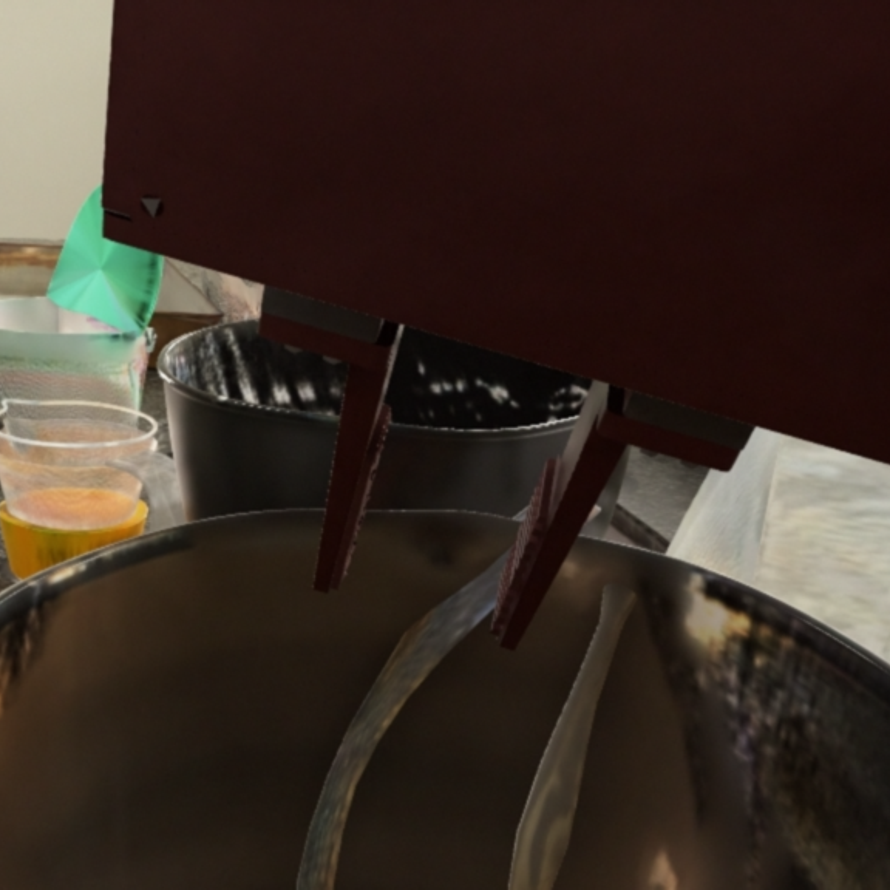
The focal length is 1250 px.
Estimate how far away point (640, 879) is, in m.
0.351
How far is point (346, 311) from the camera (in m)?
0.237
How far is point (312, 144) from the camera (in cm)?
21.4
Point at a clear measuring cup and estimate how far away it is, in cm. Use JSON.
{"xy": [73, 462], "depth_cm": 76.9}
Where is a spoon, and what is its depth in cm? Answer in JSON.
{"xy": [560, 764], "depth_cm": 32.7}
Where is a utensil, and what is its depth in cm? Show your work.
Pixel: (419, 657)
Edges: (296, 884), (470, 582)
Size in the image = sqrt((470 - 296)**2 + (884 - 582)**2) = 349 px
Actual size ~ 9.7 cm
Depth = focal length * actual size / size in the image = 1250 * 9.7 / 349 = 34.7 cm
